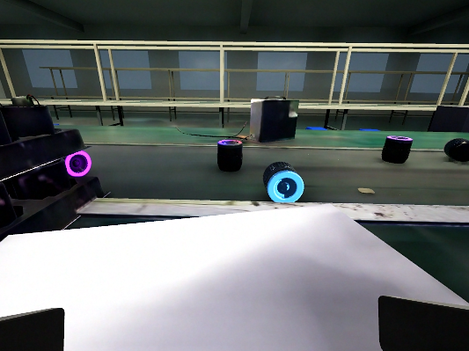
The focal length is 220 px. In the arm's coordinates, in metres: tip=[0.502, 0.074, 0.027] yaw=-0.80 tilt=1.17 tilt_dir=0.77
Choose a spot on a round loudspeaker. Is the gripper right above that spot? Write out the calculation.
Round loudspeaker: pixel (226, 149)
Going straight down, the gripper lands: below the picture
Gap right in the picture ~ -0.005 m
Gap up in the picture ~ 0.421 m
Picture right, in the arm's axes = (cos(yaw), sin(yaw)) = (cos(-0.80), sin(-0.80)) = (0.697, -0.717)
Picture up, in the arm's axes = (-sin(yaw), cos(yaw)) = (0.717, 0.697)
Move = gap right * picture right + gap up * picture up = -0.005 * (0.697, -0.717) + 0.421 * (0.717, 0.697) = (0.298, 0.297) m
Target = tip + move = (0.502, 0.074) + (0.298, 0.297) = (0.800, 0.371) m
Length of the move = sqrt(0.298**2 + 0.297**2) = 0.421 m
Lined up (within 0.02 m)? 0.421 >= 0.02, so no
